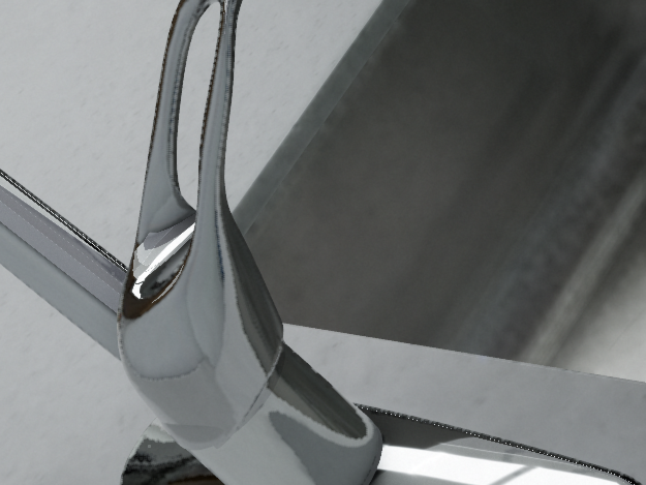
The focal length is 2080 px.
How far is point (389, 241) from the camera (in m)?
0.88
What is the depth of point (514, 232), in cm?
91.6
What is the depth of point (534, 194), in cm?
92.1
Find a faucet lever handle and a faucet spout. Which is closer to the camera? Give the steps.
Faucet lever handle: at (209, 365), depth ≈ 58.3 cm
Faucet spout: at (17, 224), depth ≈ 68.0 cm
Compare the depths: 58.3 < 68.0
Closer: faucet lever handle
